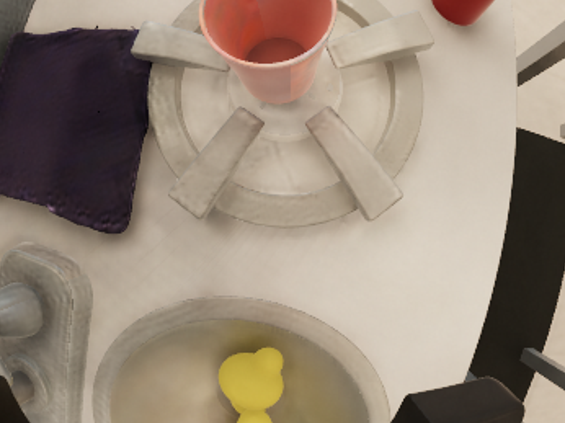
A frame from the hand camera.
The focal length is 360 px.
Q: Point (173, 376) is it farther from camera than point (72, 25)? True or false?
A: True.
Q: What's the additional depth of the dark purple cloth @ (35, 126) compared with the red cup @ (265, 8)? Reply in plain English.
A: Approximately 1.3in.
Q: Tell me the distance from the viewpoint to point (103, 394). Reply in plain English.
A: The depth is 6.6in.
